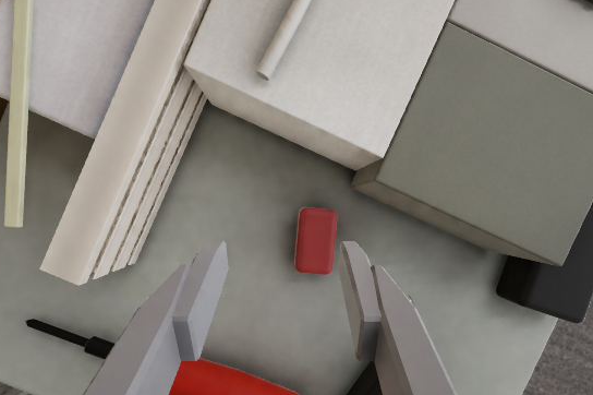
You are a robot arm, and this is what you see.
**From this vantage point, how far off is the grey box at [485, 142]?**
about 185 mm

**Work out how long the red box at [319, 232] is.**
about 44 mm

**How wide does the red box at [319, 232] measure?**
about 26 mm

